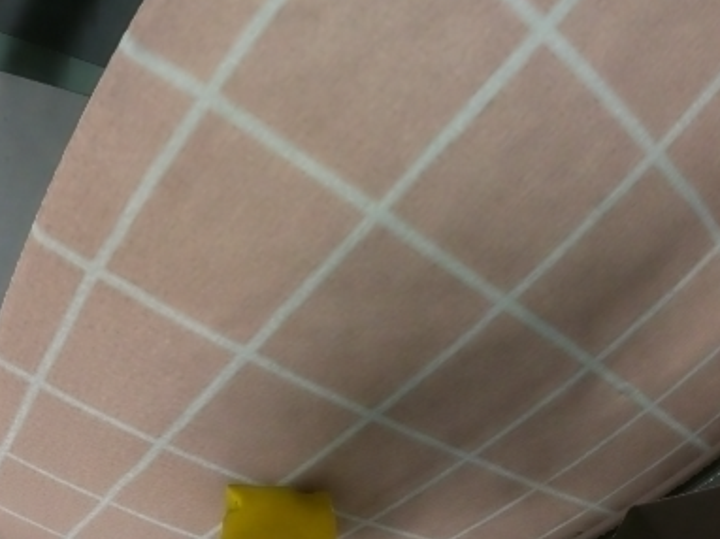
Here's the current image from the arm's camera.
[request] How long would a straight line from the spot at (146,36) to the spot at (238,255) be, in mm? Number only.
[reply] 47
[request] The spot at (155,25) — depth, in mm? Number only.
[reply] 82
[request] What depth would a depth sensor at the camera report for the spot at (146,36), in mm? Number only.
[reply] 83
[request] From the camera, how far is the spot at (291,381), in mm? Number only.
[reply] 133
[request] How far does the camera sit from the spot at (626,97), in mm? Number only.
[reply] 96
[request] What's the z-distance of the spot at (238,255) from the camera, in mm? Number only.
[reply] 110
[request] Range to the spot at (17,417), in mm? Number only.
[reply] 138
[request] what depth is the spot at (347,283) at
Report lengths in mm. Number only.
[reply] 117
